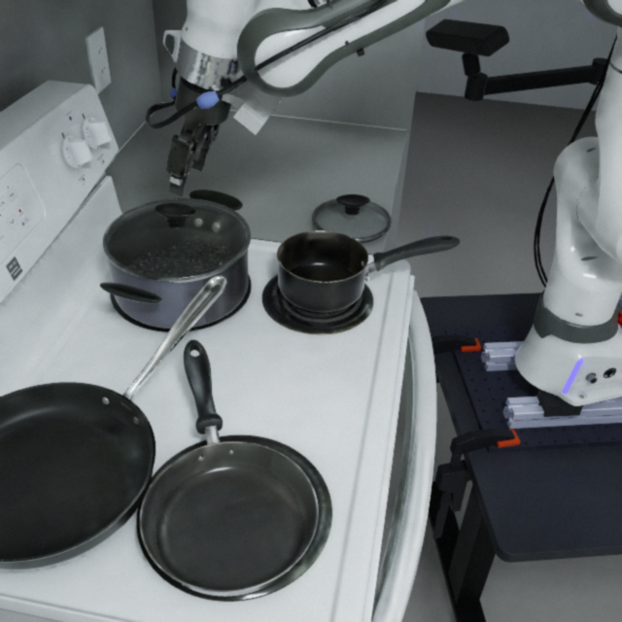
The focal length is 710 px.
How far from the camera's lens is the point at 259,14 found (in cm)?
80.8

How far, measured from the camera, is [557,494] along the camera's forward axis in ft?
3.654

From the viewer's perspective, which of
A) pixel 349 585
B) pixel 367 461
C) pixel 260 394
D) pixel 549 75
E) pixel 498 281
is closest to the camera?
pixel 349 585

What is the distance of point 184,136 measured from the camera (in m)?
0.960

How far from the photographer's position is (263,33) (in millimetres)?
796

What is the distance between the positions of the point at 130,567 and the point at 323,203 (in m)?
0.827

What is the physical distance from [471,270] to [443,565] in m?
1.407

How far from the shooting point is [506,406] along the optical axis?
1217 millimetres

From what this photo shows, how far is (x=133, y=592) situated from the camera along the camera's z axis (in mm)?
790

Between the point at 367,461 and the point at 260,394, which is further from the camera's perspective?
the point at 260,394

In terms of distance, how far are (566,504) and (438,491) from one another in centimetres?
85.2

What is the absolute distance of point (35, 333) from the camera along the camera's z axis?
1089mm

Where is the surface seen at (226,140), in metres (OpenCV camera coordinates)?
(-0.196, -0.398, 1.661)

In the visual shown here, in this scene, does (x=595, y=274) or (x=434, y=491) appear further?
(x=434, y=491)

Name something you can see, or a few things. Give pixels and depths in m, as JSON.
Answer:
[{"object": "glass lid", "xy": [170, 236], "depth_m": 1.089}, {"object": "small black frying pan", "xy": [211, 503], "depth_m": 0.865}, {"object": "stove knob", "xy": [97, 132], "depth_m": 1.177}, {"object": "black saucepan", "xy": [306, 261], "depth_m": 1.252}]

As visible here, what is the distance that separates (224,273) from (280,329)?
0.444 ft

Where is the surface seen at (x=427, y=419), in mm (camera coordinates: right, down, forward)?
(176, 164, 1079)

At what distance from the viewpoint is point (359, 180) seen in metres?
1.534
